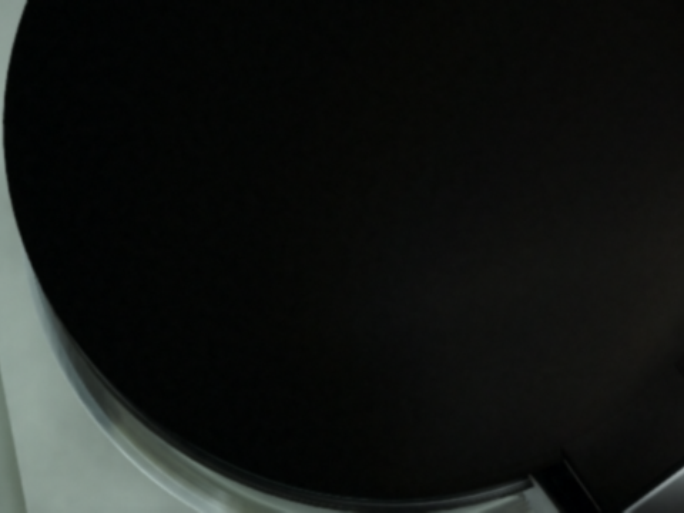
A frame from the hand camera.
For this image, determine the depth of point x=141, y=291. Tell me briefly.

110 millimeters, roughly.

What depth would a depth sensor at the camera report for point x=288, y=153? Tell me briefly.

Estimated at 113 millimeters.

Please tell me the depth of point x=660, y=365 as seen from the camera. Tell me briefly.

About 106 millimeters from the camera.

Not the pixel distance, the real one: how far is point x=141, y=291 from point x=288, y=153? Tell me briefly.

Around 29 millimeters, point to point.

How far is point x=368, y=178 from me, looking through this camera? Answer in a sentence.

Point x=368, y=178 sits about 111 millimeters away.

